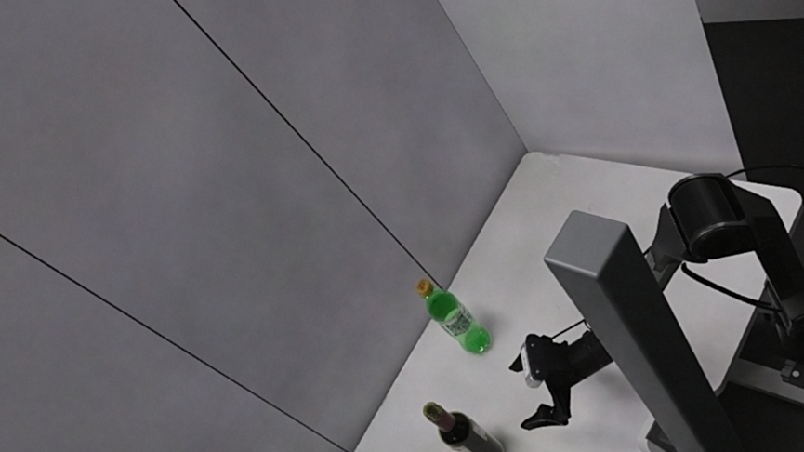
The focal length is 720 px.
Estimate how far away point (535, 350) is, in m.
1.107
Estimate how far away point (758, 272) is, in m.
1.258
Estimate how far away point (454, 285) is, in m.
1.603
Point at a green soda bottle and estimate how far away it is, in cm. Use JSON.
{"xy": [441, 309], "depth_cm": 134.0}
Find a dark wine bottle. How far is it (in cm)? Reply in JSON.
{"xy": [492, 451], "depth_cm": 128.5}
